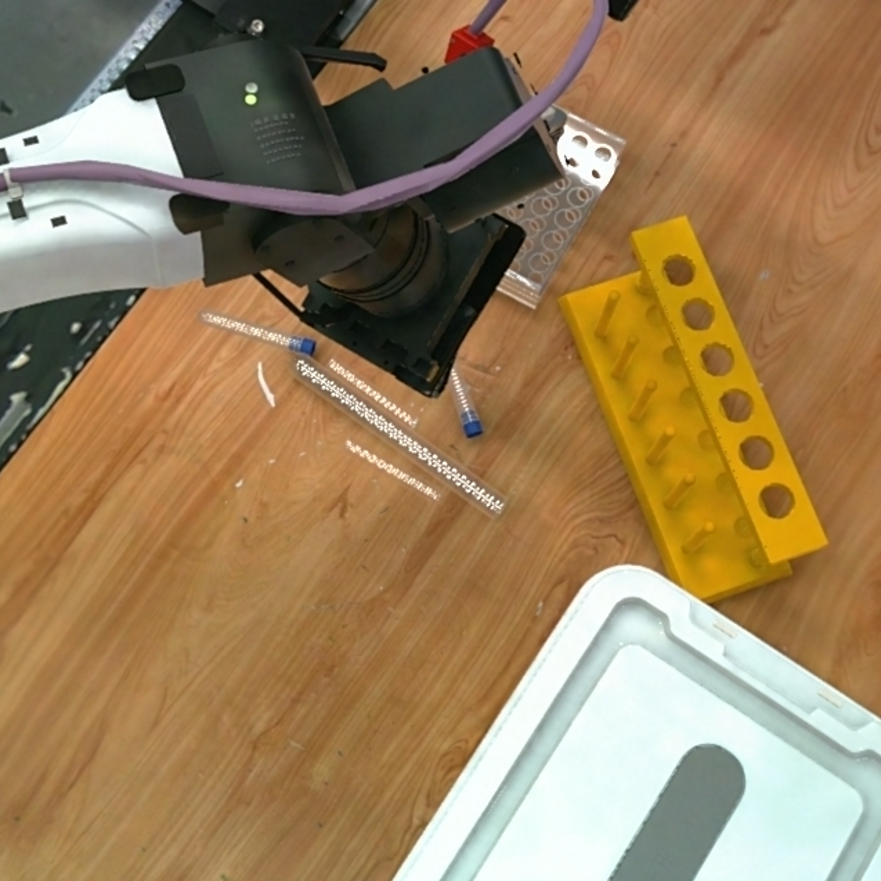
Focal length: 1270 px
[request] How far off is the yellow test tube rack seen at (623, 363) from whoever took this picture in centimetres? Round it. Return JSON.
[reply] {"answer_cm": 84}
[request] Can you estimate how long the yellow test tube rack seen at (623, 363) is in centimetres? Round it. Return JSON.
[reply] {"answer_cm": 23}
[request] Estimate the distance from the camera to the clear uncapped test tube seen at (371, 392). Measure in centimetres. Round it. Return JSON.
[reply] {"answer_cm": 87}
